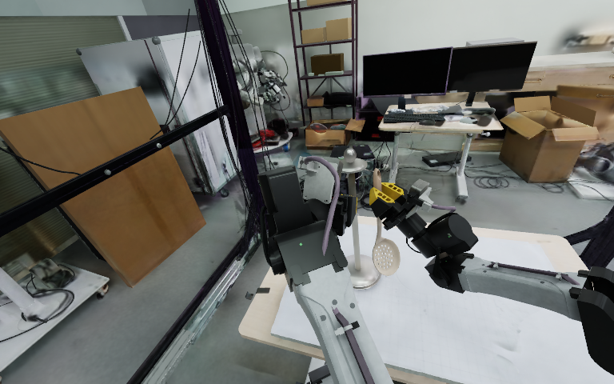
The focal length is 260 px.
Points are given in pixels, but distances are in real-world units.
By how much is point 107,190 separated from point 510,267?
195.1cm

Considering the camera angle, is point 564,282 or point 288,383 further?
point 288,383

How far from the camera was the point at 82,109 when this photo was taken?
1456 mm

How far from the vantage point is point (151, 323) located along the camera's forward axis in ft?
4.916

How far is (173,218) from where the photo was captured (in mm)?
1968

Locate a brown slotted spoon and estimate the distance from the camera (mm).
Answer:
(384,242), 750 mm

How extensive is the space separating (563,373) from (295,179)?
75.2cm

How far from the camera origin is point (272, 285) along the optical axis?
873 mm

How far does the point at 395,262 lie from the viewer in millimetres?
753

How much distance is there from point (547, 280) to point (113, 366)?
182.1cm

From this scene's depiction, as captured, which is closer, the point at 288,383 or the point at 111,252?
the point at 288,383

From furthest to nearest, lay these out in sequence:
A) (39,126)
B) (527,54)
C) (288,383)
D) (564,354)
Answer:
(527,54), (39,126), (288,383), (564,354)

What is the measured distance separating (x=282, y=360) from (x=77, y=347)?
1.169 metres

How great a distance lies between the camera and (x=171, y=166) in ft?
6.377

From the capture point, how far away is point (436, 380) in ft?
1.959

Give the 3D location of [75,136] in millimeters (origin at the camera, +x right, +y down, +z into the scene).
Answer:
(-1293, -310, 1431)

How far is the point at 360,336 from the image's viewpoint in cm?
24.4

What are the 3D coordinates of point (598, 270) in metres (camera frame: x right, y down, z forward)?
(0.453, 0.122, 0.398)
